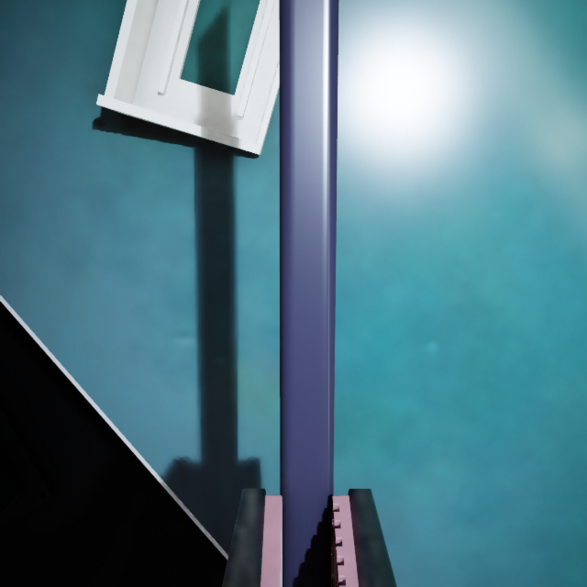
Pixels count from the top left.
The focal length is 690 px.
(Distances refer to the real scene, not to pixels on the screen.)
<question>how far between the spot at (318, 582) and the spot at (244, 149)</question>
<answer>0.133 metres</answer>
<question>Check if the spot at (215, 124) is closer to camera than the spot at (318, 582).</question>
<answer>No</answer>
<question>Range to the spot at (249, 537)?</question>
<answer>0.114 metres</answer>
